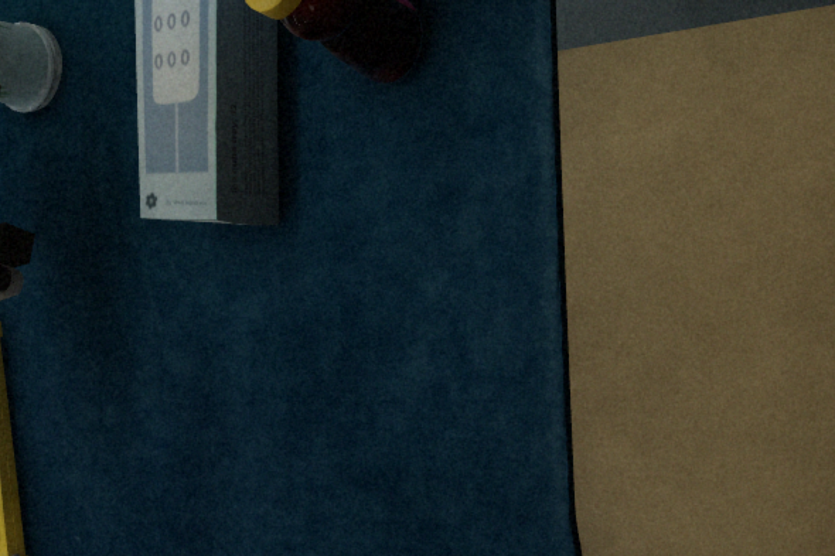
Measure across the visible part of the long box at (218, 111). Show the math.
Physical size ≈ 9.6 cm
Edge pixels: (137, 113), (277, 111)
Apparent size = √((277 - 137)² + (113 - 111)²) = 140 px
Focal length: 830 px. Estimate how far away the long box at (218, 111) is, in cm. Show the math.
Distance = focal length × physical size / apparent size = 830 × 9.6 / 140 = 56.9 cm
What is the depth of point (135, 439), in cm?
69.9
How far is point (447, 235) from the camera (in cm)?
56.4
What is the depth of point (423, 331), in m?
0.577
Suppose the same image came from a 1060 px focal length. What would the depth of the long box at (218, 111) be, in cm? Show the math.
Distance = focal length × physical size / apparent size = 1060 × 9.6 / 140 = 72.7 cm
